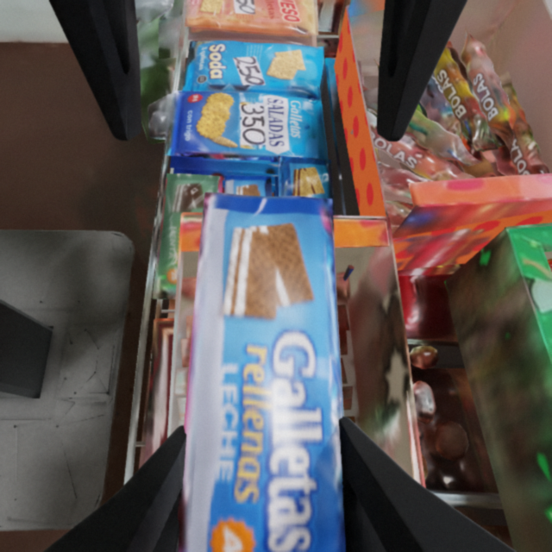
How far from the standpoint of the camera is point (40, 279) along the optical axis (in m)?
0.761

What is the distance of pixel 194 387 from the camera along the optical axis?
10.3 cm

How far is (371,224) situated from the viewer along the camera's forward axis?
0.215m

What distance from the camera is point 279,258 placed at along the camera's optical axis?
11.2cm

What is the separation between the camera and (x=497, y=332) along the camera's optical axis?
0.722 feet

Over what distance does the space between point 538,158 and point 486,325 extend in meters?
0.115

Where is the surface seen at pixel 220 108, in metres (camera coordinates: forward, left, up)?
(0.340, 0.045, 0.137)

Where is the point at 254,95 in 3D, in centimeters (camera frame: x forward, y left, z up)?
(35.1, 1.8, 15.2)

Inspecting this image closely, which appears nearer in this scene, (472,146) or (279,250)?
(279,250)

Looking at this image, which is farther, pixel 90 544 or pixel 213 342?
pixel 213 342

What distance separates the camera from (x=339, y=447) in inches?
3.98

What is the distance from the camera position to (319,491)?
95 millimetres

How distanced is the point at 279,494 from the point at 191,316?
185 millimetres

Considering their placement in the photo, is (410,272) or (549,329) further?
(410,272)

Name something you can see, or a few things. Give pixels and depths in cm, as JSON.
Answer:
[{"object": "colourful candy tube", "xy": [501, 116], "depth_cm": 26.2}, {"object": "candy ball tube", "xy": [472, 121], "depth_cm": 27.1}, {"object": "blue sandwich cookie pack", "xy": [241, 462], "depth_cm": 9.4}, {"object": "light blue cracker pack", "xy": [209, 67], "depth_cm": 35.8}]

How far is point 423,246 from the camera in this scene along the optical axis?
240mm

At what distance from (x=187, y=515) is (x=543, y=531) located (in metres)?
0.191

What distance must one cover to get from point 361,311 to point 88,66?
201 millimetres
